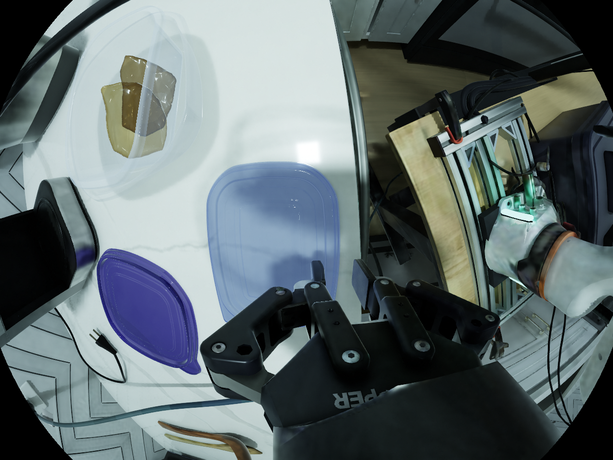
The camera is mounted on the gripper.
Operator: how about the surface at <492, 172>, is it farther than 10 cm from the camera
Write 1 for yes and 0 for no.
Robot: 1
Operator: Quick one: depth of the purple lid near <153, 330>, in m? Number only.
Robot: 0.231
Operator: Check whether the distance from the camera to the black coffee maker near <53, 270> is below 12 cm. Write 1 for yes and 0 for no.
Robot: 0
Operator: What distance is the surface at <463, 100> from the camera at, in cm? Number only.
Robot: 31.1
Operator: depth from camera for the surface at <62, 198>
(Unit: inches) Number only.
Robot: 6.3
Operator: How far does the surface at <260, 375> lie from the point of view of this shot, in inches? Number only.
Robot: 2.7
